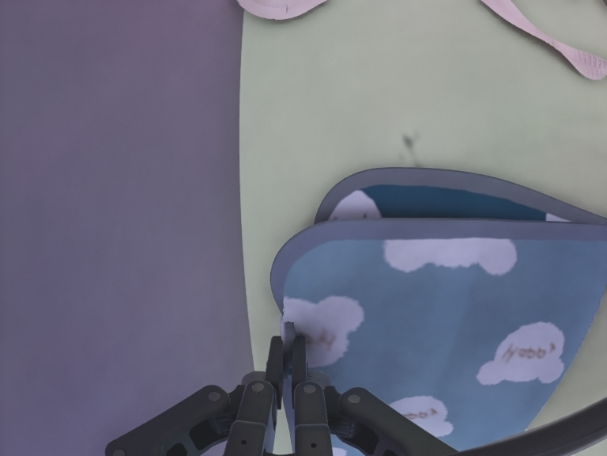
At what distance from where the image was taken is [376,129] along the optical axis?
136 millimetres

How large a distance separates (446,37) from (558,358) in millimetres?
214

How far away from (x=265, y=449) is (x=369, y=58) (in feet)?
0.61

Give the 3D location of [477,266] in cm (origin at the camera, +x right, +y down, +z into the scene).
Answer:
(9.2, 2.0, 12.3)

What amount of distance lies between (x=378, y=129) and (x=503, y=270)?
0.10 meters

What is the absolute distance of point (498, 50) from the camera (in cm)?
9.8

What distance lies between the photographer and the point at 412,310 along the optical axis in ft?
0.44

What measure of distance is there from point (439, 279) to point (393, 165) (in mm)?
65

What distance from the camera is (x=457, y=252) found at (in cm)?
12.3

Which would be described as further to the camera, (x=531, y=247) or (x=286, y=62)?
(x=286, y=62)

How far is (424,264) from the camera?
12.6 centimetres

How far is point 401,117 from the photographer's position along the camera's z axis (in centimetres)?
13.0

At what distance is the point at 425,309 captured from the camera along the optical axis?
133mm

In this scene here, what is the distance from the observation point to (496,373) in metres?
0.13

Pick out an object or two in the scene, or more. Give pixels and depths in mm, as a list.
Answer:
- pink ribbon (514, 13): 84 mm

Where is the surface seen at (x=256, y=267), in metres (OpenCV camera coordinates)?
(-0.033, 0.027, 0.189)

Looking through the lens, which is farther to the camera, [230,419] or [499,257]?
[499,257]

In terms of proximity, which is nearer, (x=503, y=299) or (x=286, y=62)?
(x=503, y=299)
